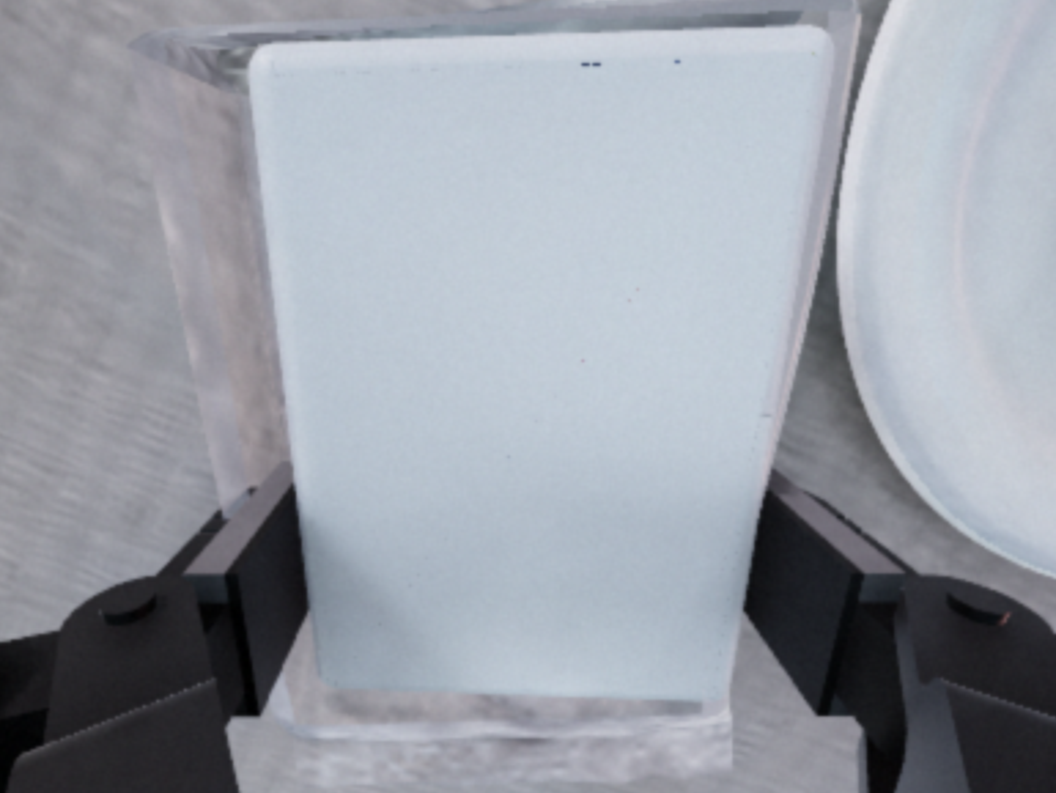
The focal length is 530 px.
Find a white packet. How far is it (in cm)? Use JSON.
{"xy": [514, 314], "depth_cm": 7.2}
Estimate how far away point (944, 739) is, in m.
0.038
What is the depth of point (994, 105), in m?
0.094
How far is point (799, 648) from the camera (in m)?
0.073
